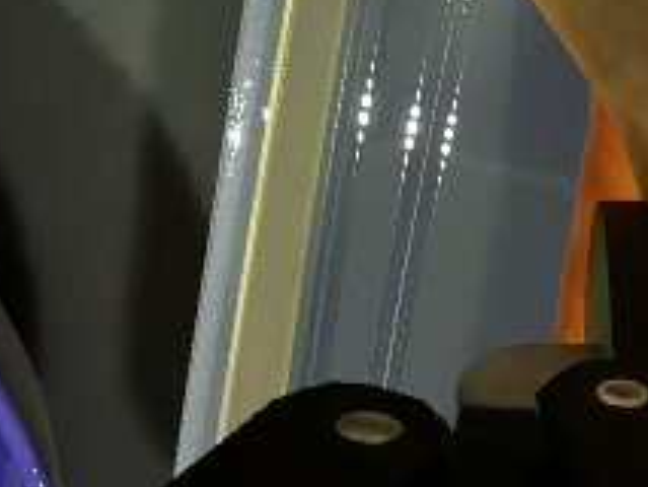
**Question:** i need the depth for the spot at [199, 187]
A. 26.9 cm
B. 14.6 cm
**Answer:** A

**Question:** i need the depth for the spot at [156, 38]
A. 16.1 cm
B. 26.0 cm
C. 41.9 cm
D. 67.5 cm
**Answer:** B

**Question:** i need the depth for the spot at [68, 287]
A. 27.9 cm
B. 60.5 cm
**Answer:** A

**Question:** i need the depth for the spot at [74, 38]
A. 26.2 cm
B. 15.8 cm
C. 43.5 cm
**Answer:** A

